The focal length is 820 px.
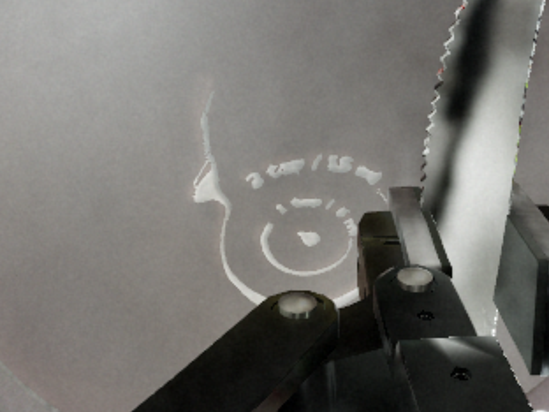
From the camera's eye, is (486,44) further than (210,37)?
No

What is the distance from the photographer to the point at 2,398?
0.286 meters

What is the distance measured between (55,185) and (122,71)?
0.043 m

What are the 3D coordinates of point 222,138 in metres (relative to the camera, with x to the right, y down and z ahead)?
(-0.015, -0.020, 0.236)

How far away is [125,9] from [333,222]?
9.1 cm

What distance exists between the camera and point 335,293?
0.271 metres

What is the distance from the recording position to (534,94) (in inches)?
9.23

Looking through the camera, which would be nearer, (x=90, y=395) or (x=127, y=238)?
(x=127, y=238)

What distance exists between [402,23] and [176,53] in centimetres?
6.2

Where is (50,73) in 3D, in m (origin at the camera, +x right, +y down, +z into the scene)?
(-0.061, -0.036, 0.223)

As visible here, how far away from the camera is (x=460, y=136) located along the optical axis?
0.138m

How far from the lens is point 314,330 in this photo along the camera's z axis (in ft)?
0.377

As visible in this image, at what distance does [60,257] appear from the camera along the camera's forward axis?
0.257 meters

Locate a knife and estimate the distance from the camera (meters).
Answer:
[502,39], 0.125 meters

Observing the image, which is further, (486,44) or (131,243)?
(131,243)

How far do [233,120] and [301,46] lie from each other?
2.9 centimetres

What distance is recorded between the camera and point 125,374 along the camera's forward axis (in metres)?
0.286

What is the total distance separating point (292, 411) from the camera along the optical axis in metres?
0.119
